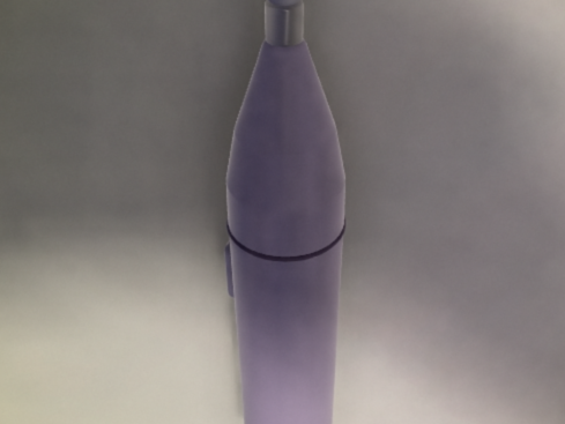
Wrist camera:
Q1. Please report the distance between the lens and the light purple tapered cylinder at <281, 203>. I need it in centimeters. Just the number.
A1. 10.6

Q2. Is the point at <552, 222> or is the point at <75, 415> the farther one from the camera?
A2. point at <75, 415>

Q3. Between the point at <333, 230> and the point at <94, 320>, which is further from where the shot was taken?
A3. point at <94, 320>

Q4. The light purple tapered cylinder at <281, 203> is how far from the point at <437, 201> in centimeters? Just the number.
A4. 4.4

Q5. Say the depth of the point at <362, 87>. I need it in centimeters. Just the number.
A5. 11.8

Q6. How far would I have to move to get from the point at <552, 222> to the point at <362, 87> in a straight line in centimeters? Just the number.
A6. 5.5

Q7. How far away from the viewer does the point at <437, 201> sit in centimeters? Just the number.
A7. 13.5

